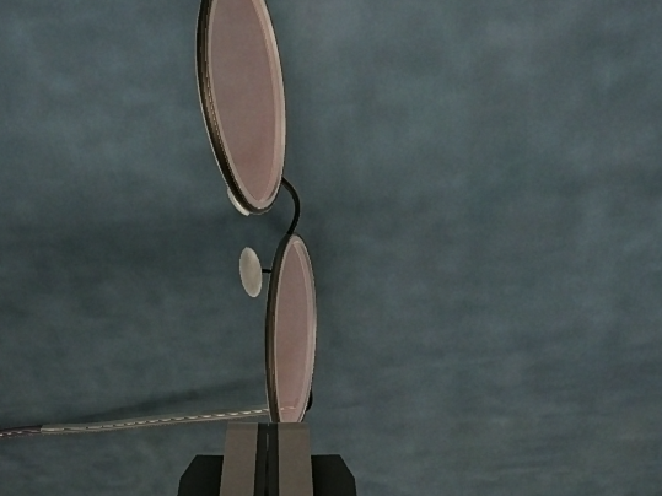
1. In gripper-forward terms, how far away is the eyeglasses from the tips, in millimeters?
60 millimeters
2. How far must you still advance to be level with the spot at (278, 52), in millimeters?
98 millimeters
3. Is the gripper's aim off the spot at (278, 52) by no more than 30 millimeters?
No
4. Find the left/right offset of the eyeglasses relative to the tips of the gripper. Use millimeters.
Left 7 millimeters
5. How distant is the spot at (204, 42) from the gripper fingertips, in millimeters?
81 millimeters
